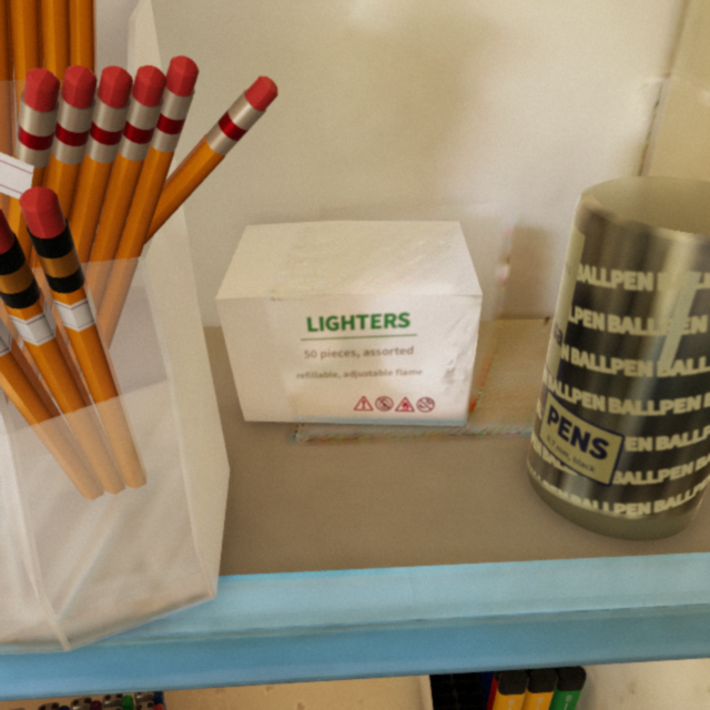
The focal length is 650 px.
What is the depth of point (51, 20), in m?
0.179
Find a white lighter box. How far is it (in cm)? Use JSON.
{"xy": [291, 331], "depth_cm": 35.1}
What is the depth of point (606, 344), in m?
0.270
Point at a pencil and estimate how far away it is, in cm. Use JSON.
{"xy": [134, 133], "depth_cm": 15.5}
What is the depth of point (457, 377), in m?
0.365
